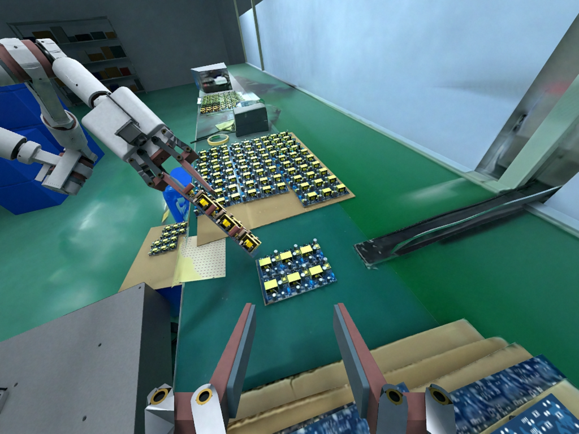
distance the circuit panel seen at x=297, y=281 and the long black bracket seen at x=468, y=216 They're about 405 millimetres apart.
I want to know how far the dark grey box seen at x=247, y=121 is from the camera. Estimated at 857 millimetres.
What's the depth to the brown cardboard tray seen at x=288, y=201? The brown cardboard tray seen at x=288, y=201 sits about 518 millimetres away.
am i right that the long black bracket seen at x=468, y=216 is further from camera than pixel x=371, y=346
(Y/N) Y
